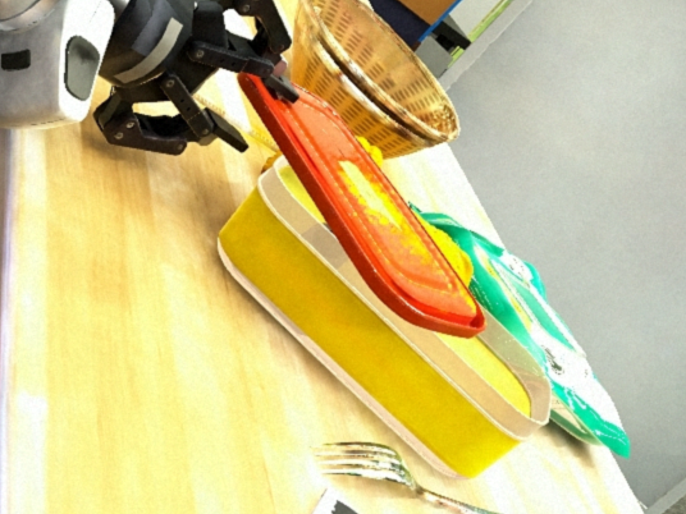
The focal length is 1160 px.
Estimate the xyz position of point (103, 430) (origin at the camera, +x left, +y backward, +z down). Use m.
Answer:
(0.107, -0.519, 0.077)

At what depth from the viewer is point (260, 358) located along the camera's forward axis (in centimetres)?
67.6

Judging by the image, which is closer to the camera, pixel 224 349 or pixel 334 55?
pixel 224 349

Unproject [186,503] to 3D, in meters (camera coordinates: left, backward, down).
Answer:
(0.071, -0.524, 0.111)

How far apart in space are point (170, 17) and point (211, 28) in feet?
0.150

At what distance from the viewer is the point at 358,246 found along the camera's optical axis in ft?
2.223

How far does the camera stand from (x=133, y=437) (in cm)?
53.1

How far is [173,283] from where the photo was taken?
2.190ft

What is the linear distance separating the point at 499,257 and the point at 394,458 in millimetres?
429

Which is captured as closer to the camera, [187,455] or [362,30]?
[187,455]

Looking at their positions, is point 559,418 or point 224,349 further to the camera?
point 559,418

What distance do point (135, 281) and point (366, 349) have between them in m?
0.152

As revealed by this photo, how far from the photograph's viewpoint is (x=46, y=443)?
1.592ft

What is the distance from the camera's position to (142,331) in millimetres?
604

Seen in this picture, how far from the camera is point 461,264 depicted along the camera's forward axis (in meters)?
0.922

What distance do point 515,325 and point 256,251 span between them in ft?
0.921

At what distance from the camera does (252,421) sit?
61.8 centimetres
